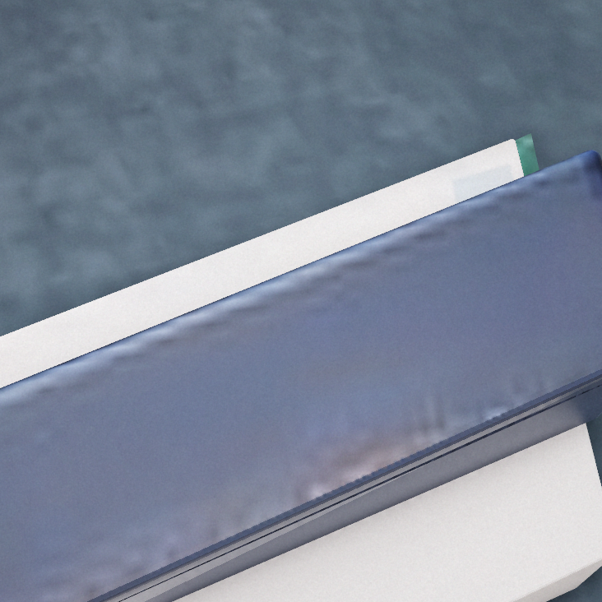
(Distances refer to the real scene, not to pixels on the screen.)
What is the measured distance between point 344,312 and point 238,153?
0.109 m

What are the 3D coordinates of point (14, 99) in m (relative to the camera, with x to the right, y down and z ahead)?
(-0.090, -0.063, 0.420)

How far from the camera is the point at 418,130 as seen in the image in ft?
1.364

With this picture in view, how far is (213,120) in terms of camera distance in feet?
1.367

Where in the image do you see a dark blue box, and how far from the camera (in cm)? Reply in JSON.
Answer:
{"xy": [377, 498], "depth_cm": 32.2}

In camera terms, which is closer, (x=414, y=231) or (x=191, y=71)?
(x=414, y=231)

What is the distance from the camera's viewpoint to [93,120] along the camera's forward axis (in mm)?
416

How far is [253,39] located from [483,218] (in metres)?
0.134

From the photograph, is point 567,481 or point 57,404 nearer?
point 57,404

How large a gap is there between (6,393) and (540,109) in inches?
7.83

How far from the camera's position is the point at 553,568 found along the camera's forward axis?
12.89 inches

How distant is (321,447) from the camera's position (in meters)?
0.302

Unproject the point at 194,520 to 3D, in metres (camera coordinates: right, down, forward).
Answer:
(-0.023, 0.048, 0.293)

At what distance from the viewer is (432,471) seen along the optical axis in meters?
0.322

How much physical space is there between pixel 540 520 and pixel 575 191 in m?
0.082

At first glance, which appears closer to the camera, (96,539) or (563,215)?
(96,539)

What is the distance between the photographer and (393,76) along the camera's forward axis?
42.5 centimetres

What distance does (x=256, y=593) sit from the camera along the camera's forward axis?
1.062ft
